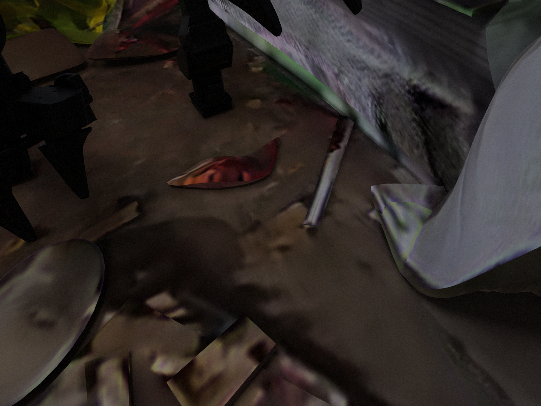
[request] In this photo, does the thin stick at (330, 174) lie less than 1000mm from the point the shot was taken from? (Y/N)
[reply] Y.
[request] From where the camera sits, does the wooden offcut at (223, 373) lie nearer than the red leaf-shaped scrap at (259, 160)? (Y/N)
[reply] Y.
[request] what is the distance from camera to the surface at (428, 100) minus the distance to the surface at (17, 94)
[reply] ~194mm.
